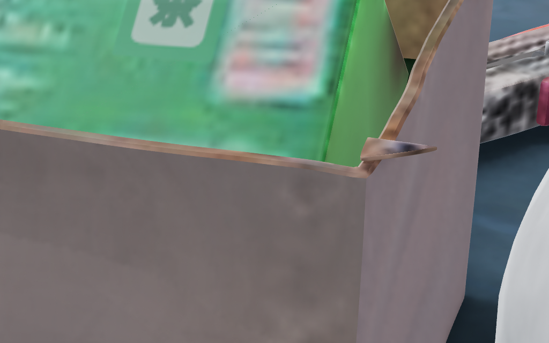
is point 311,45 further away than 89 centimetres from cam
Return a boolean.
False
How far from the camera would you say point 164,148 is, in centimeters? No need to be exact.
About 42 centimetres from the camera.
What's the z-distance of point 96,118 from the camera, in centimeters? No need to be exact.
It's 48 centimetres away.
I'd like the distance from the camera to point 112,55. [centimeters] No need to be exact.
49 centimetres.
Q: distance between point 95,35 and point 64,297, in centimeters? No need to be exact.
Best guess: 8 centimetres.
